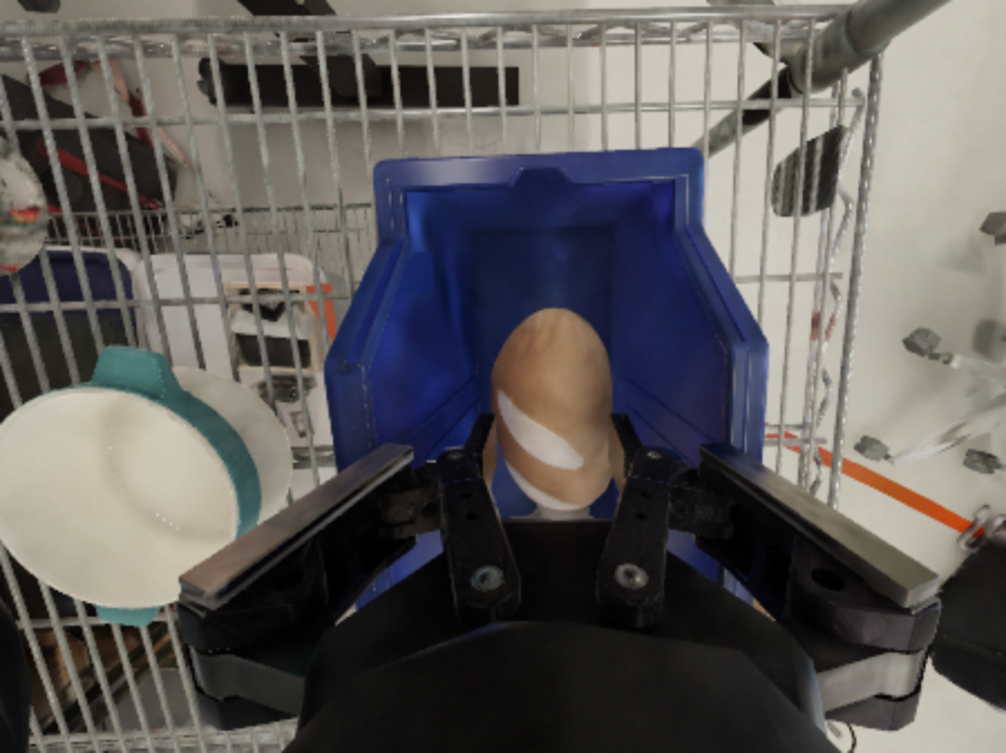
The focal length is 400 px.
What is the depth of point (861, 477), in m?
1.082
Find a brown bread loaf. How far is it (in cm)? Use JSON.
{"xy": [551, 358], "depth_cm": 16.2}
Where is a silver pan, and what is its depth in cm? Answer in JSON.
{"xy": [27, 199], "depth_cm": 22.2}
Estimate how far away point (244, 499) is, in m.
0.213
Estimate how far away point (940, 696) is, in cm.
123.8
